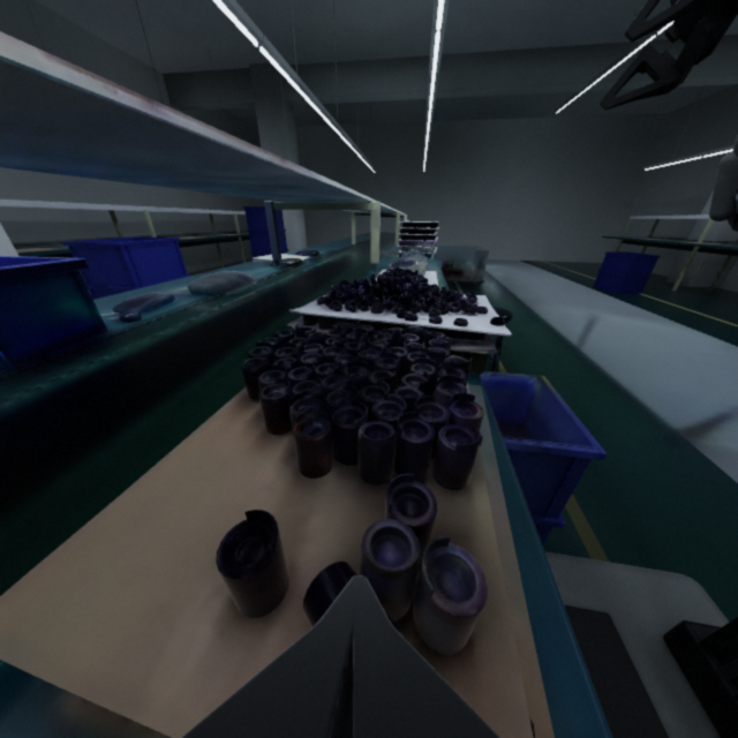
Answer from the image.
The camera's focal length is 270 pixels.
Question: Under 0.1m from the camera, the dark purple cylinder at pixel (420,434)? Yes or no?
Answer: no

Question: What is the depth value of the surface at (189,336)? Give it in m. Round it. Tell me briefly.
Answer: I'd estimate 0.68m.

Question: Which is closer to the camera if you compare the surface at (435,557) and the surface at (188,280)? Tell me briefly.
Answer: The closer one is the surface at (435,557).

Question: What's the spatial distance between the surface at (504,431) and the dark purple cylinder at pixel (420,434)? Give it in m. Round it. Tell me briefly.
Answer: Somewhere around 0.85m.

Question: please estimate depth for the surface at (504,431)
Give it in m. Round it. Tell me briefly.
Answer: That's 0.94m.

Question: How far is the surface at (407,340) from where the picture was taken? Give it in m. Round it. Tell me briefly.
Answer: 0.37m from the camera.

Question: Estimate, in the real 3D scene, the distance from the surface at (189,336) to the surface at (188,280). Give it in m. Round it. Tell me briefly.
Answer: ~0.75m

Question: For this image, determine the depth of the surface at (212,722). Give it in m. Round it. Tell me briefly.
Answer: Somewhere near 0.03m.

